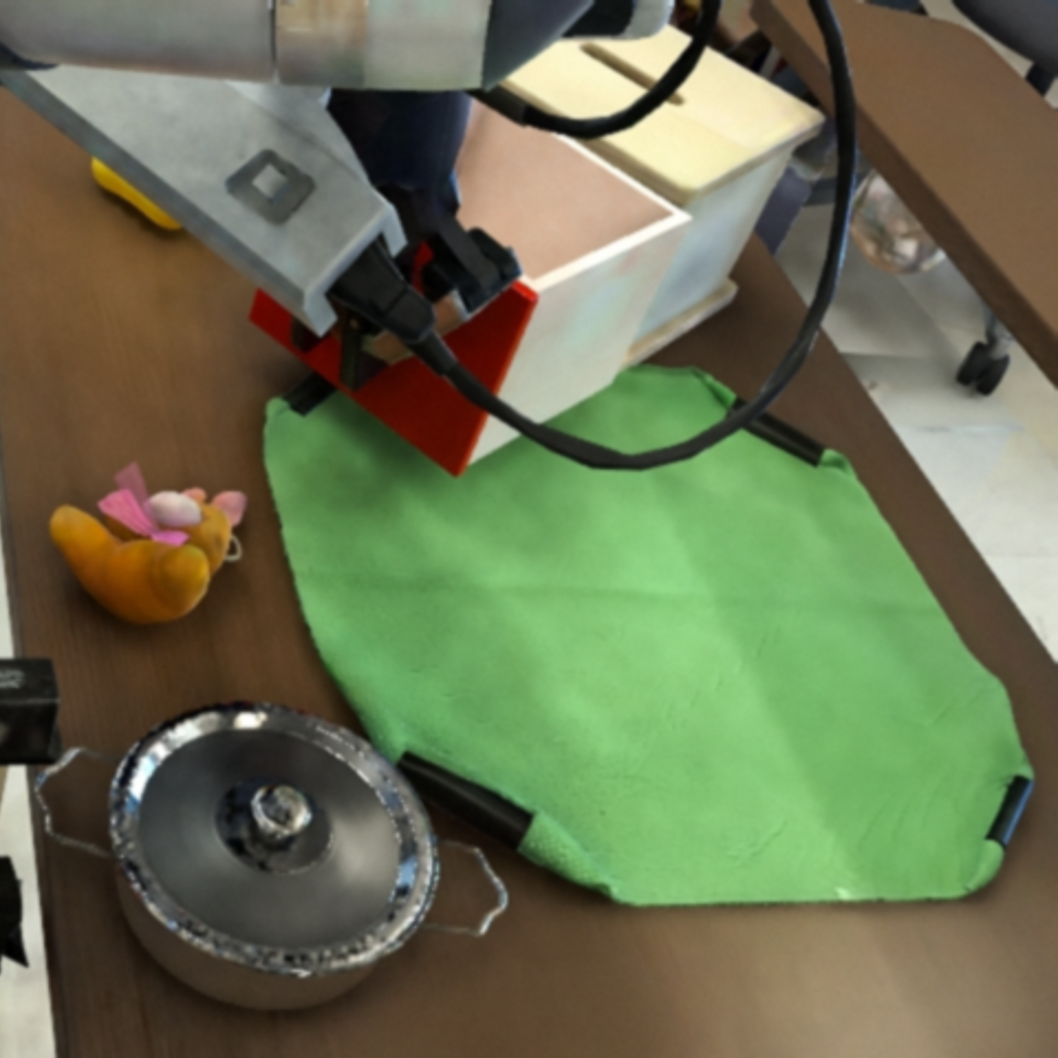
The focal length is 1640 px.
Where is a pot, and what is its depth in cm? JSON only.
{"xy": [281, 995], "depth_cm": 46.8}
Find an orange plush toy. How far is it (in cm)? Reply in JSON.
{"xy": [155, 536], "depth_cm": 57.1}
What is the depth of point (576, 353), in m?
0.679
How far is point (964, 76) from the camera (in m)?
0.864
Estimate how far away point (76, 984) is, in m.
0.466
